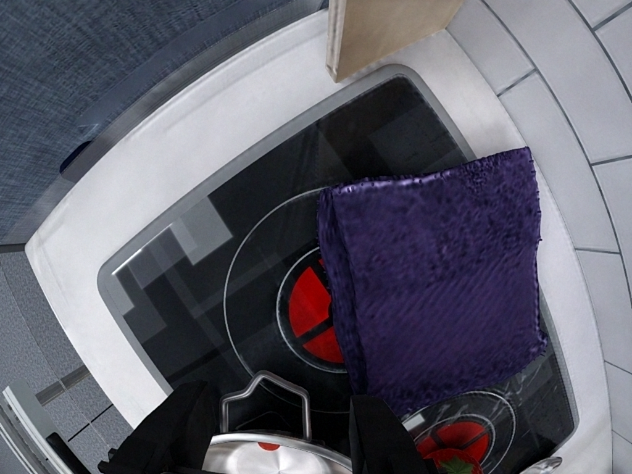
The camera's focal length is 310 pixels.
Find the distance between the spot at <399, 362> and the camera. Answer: 11.8 centimeters
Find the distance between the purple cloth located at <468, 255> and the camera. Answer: 11.7 centimeters
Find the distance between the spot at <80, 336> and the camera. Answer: 13.5 centimeters
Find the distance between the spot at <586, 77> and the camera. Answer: 7.5 centimeters
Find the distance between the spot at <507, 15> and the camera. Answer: 9.0 centimeters
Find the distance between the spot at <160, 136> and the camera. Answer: 13.2 centimeters
